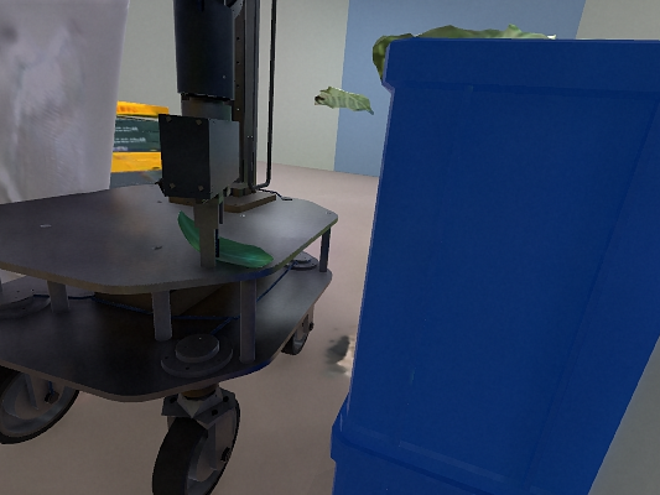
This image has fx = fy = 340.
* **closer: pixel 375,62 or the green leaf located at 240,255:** pixel 375,62
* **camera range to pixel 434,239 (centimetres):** 23.7
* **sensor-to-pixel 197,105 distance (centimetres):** 35.2
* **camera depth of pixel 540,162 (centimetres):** 20.3
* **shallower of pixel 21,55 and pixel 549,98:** pixel 549,98
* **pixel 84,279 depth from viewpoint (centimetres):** 37.1
